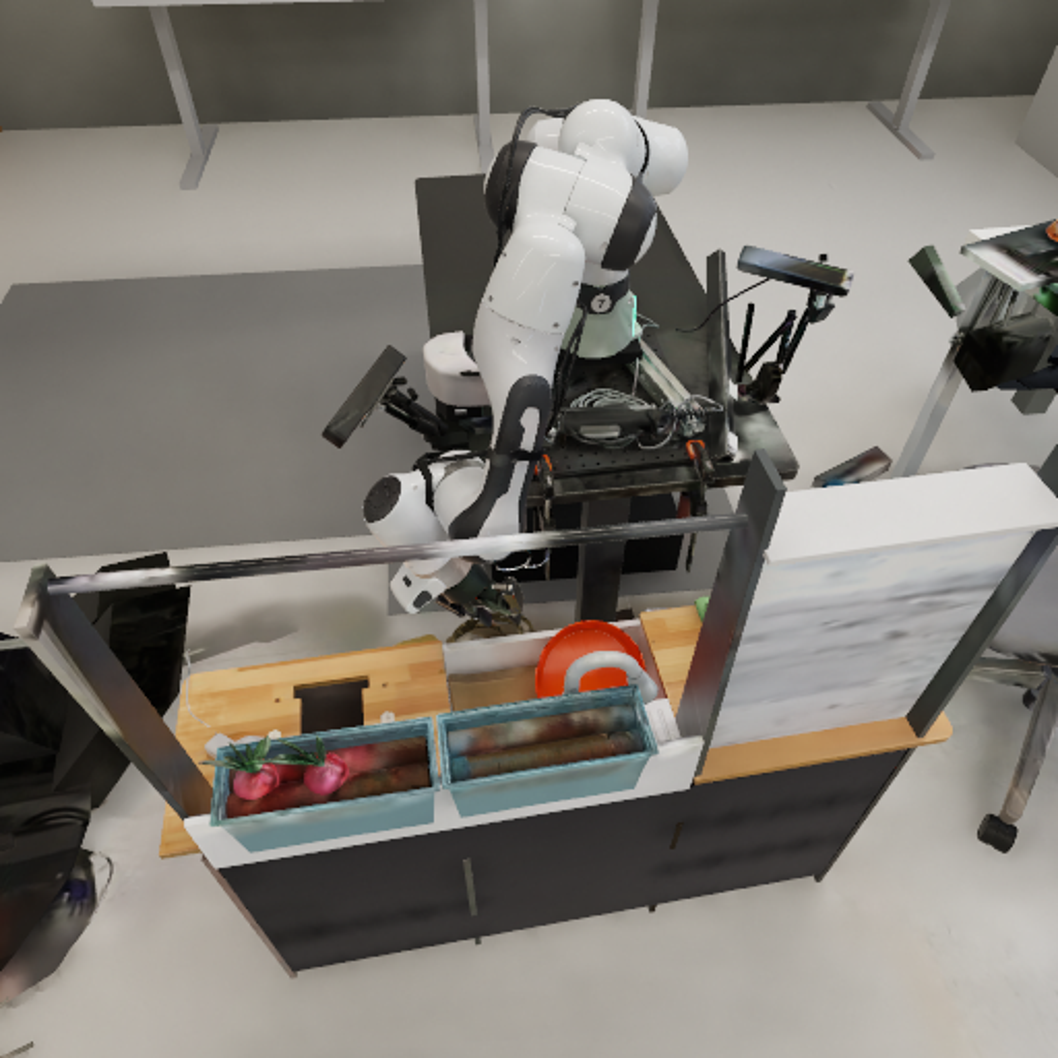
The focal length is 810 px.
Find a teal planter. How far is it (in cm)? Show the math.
Position in the image: (474, 747)
Endpoints: (440, 767), (652, 732)
Apparent size = sqrt((652 - 440)^2 + (767 - 732)^2) = 215 px
Real size: about 26.5 cm
Distance from the camera = focal length * real size / apparent size = 810 * 26.5 / 215 = 99.8 cm
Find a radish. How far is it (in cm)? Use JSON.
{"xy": [319, 771], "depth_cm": 96.2}
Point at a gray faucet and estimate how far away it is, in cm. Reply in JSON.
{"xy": [600, 660], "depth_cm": 101.7}
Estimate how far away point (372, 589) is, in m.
2.099
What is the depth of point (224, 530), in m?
2.233
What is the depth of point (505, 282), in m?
0.944
